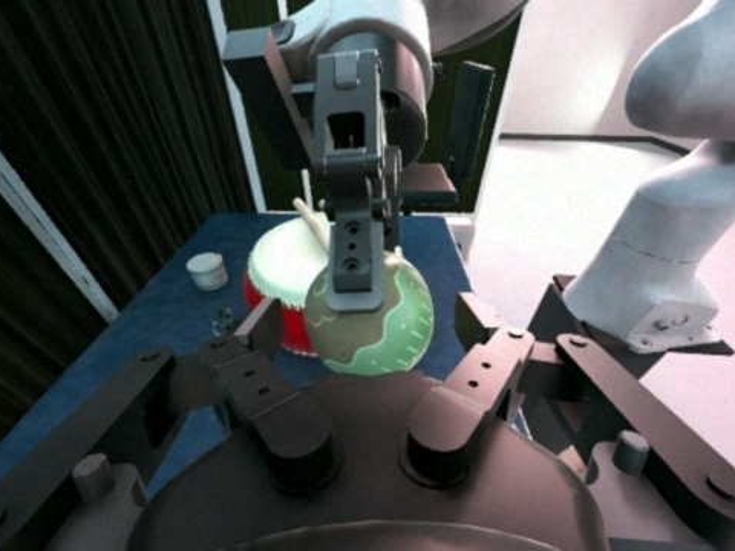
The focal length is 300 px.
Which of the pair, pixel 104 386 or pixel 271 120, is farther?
pixel 271 120

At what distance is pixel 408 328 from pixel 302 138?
0.172m

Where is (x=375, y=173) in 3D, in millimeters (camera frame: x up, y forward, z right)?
(37, 108, 4)

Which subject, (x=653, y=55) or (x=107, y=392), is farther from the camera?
(x=653, y=55)

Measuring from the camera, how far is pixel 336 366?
0.426 ft

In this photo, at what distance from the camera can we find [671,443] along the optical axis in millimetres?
58

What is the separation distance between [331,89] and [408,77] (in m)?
0.078

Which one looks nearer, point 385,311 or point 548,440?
point 385,311

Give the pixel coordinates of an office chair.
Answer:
[470, 81]

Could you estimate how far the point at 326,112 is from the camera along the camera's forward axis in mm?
114

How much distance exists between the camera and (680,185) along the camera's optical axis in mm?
340

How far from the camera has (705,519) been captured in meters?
0.047

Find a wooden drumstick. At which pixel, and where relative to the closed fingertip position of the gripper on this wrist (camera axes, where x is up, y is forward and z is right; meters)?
[313,222], offset (0.096, 0.297, -0.081)

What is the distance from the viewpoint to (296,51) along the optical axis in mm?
188

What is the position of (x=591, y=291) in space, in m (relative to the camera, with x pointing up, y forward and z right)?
(-0.025, 0.457, 0.362)

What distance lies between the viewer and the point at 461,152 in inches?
53.96

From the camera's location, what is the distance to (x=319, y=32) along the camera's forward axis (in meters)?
0.181

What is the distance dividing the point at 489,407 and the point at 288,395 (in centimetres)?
4.5
